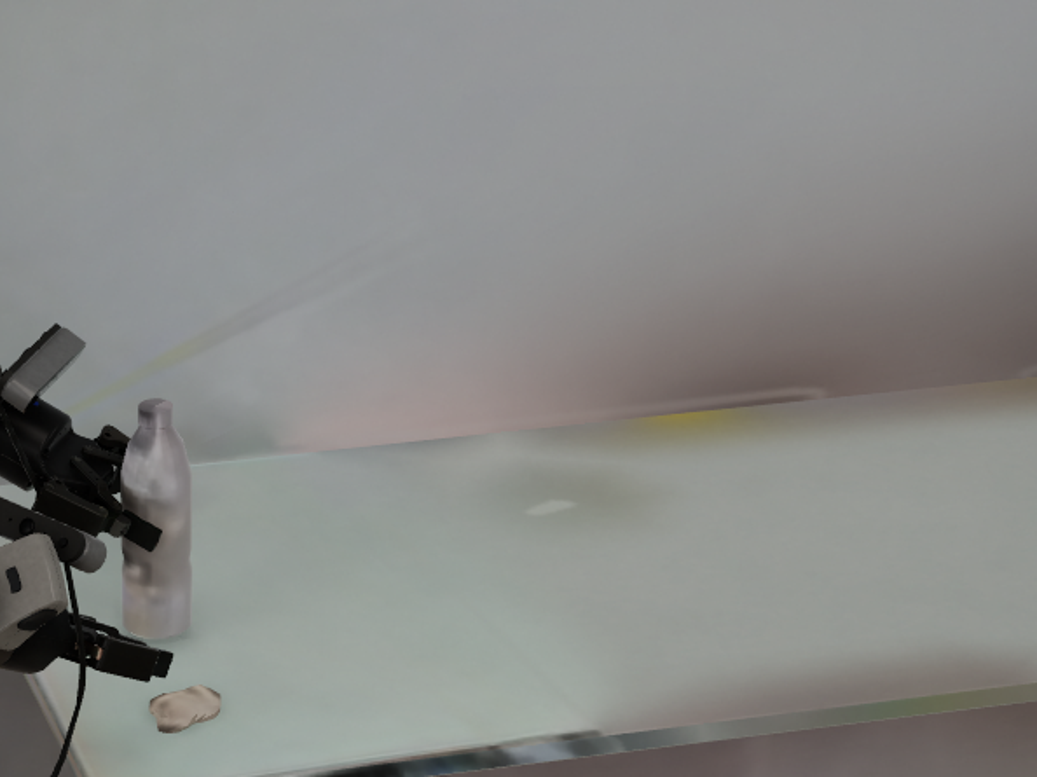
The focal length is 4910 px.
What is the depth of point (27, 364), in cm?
415.7
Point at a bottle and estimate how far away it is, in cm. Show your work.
Location: (156, 474)
Endpoints: (156, 398), (156, 639)
Size in pixels = 639 − 398 = 241 px
Physical size ≈ 21.3 cm
Depth = focal length × physical size ÷ size in pixels = 4910 × 21.3 ÷ 241 = 434.0 cm
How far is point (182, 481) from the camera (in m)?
4.178
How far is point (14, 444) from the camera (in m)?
4.164
